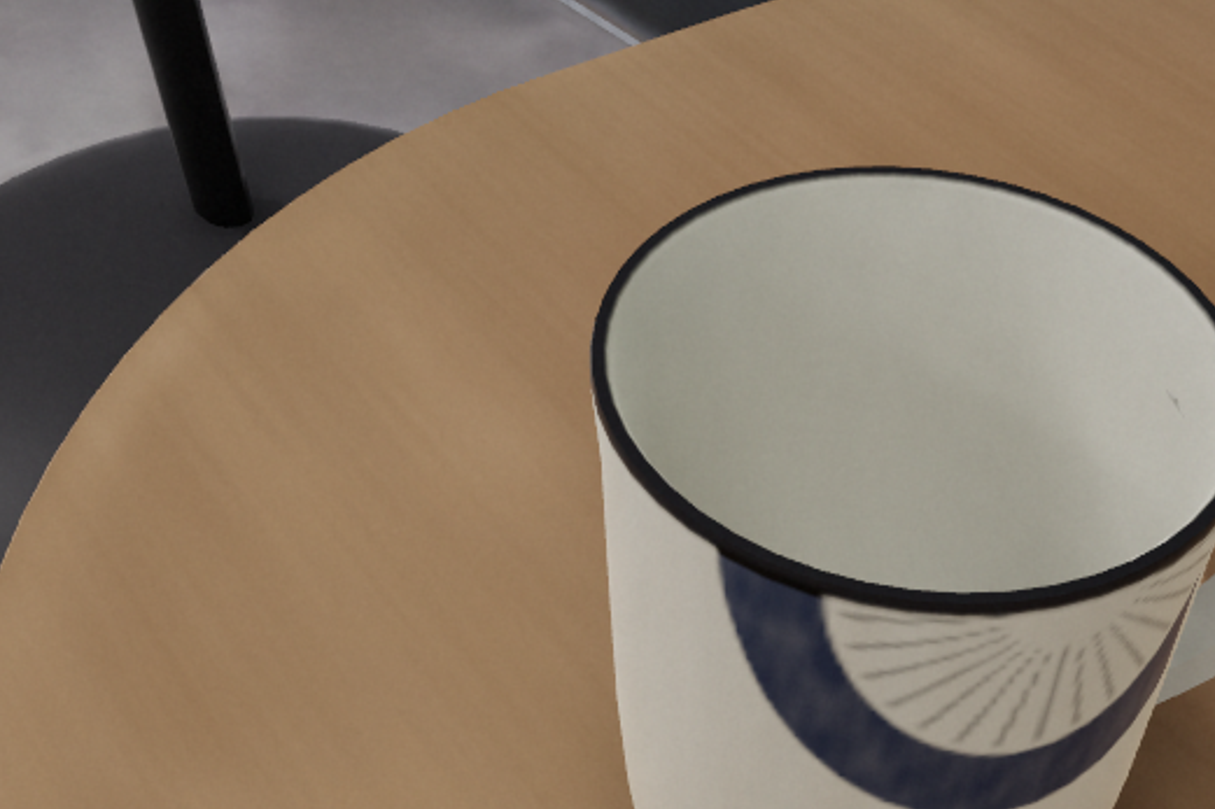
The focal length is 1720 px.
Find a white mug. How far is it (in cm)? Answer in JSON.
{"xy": [880, 469], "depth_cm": 27.0}
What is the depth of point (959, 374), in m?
0.26
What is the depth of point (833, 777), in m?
0.20
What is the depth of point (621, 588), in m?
0.21
